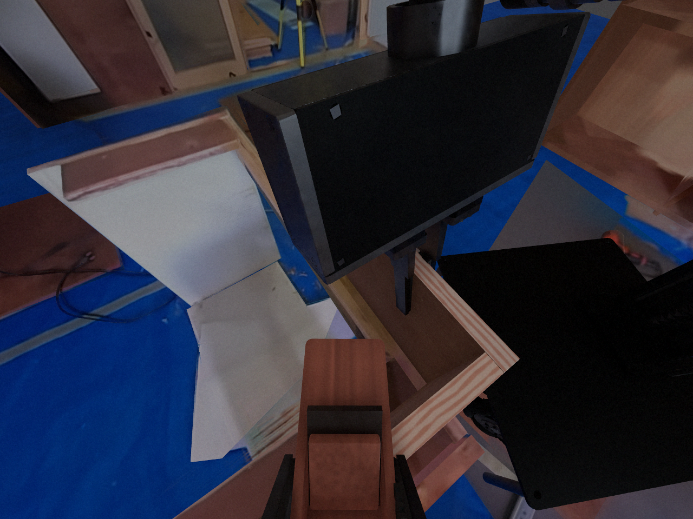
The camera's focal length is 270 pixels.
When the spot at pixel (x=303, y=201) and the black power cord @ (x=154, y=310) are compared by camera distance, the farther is the black power cord @ (x=154, y=310).
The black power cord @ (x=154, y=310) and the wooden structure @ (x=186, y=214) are 47.2 centimeters apart.
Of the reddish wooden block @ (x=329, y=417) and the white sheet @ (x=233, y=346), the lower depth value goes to the reddish wooden block.
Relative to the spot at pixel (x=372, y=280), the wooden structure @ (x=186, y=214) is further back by 41.7 centimeters.
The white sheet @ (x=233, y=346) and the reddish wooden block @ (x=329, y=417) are 87.1 centimeters apart.
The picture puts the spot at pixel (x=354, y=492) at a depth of 10.7 centimeters.
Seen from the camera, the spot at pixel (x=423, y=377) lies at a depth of 29.2 centimeters.
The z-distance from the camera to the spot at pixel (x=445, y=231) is 18.5 centimeters.
